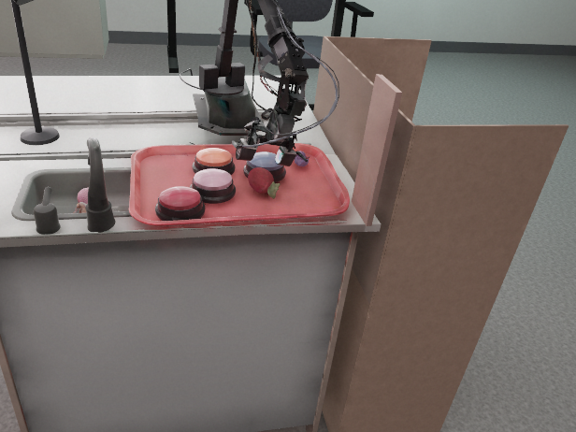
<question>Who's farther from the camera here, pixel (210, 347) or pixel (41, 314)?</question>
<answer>pixel (210, 347)</answer>
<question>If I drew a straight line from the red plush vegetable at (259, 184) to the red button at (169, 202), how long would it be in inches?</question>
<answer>7.2 inches</answer>
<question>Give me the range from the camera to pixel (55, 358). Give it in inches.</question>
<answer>39.9 inches</answer>
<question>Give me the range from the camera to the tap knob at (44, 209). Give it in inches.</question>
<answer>32.8 inches</answer>
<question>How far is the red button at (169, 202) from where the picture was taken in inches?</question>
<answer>35.0 inches</answer>
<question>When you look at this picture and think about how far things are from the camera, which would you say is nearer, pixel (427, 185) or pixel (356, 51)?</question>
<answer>pixel (427, 185)</answer>
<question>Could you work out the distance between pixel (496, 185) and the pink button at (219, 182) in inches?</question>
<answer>20.4 inches</answer>
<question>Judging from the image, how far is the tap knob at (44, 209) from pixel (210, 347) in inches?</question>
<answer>17.9 inches</answer>
